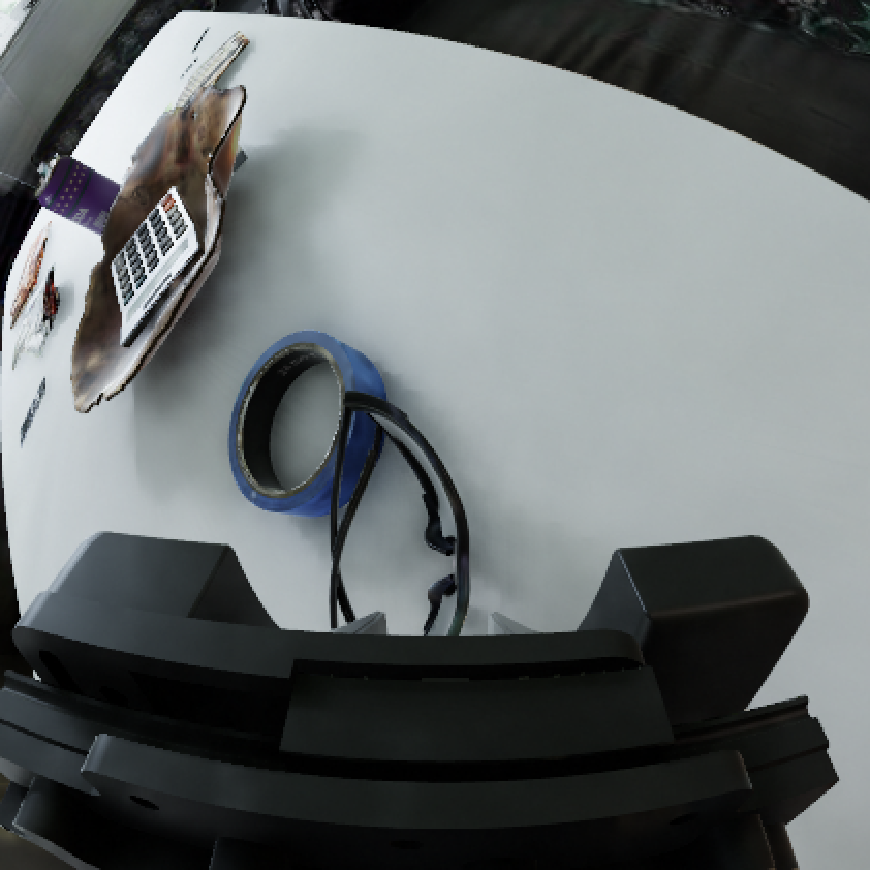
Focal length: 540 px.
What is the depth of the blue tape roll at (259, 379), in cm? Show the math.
Actual span: about 9.3 cm
Edge pixels: (257, 506), (338, 340)
Span in pixels = sqrt((338 - 257)^2 + (506 - 340)^2) = 185 px
Distance from the camera = focal length * actual span / span in pixels = 540 * 9.3 / 185 = 27.1 cm
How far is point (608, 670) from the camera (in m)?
0.038
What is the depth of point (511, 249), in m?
0.250
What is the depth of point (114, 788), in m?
0.027
